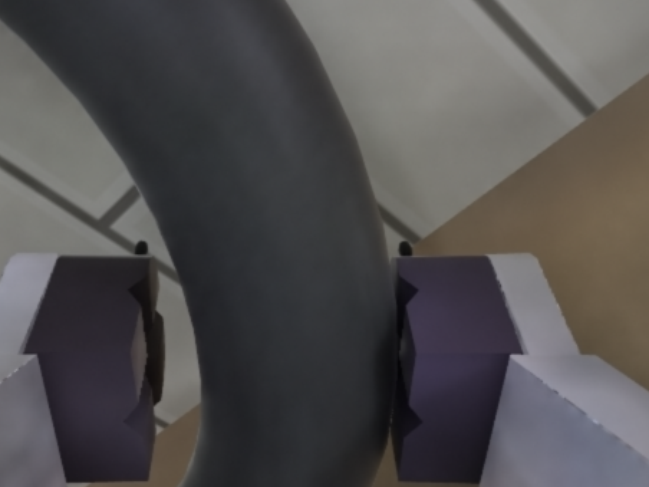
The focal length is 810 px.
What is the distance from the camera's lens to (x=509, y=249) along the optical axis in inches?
5.26

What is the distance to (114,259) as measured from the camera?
8.1 cm

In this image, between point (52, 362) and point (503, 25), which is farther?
point (503, 25)

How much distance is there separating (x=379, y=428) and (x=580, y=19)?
0.256ft

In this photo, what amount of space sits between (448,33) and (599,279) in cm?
4.4

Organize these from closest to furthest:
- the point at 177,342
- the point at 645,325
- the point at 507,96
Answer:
the point at 645,325 → the point at 507,96 → the point at 177,342

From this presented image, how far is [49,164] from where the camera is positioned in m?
0.138

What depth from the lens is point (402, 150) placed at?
0.140 metres

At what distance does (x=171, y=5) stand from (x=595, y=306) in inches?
3.06

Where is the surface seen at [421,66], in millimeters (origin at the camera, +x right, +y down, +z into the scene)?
(15, -28, 130)

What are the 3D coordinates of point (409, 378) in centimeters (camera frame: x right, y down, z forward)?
(0.8, 1.2, 7.4)

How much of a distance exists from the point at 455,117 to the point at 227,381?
77 mm

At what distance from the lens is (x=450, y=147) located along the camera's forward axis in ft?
0.459

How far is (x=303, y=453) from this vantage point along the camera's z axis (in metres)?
0.075

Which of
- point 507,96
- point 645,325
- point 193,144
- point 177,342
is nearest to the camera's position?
point 193,144

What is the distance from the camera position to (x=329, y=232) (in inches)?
2.67

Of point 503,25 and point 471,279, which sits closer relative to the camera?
point 471,279

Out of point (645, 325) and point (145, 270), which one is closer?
point (145, 270)

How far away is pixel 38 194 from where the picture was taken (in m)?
0.142

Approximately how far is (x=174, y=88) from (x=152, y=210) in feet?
0.042

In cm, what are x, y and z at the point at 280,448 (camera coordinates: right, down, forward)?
(-0.4, 1.9, 7.5)

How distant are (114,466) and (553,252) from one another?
0.076 metres

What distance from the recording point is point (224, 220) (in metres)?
0.065
